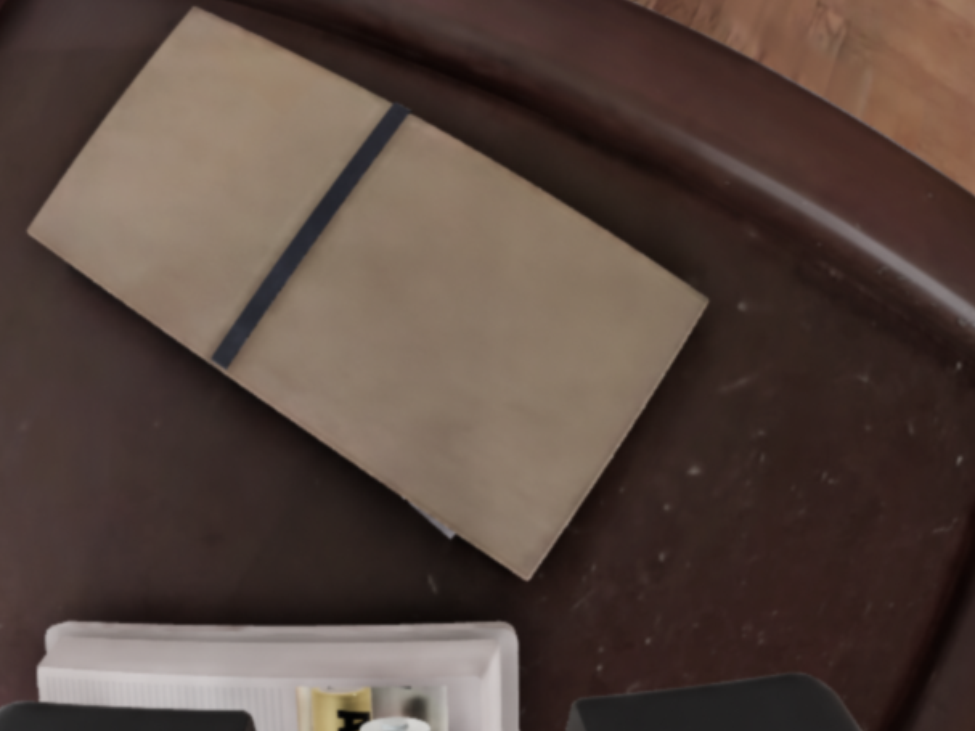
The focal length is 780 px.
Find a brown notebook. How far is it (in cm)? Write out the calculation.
Pixel: (191, 208)
Edges: (275, 409), (456, 139)
Size in pixels = √((456 − 275)² + (409 − 139)²) = 325 px
Physical size ≈ 8.0 cm
Depth = focal length × physical size ÷ size in pixels = 780 × 8.0 ÷ 325 = 19.2 cm
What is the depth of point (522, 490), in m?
0.175
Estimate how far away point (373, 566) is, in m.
0.200
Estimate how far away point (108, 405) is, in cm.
21.1
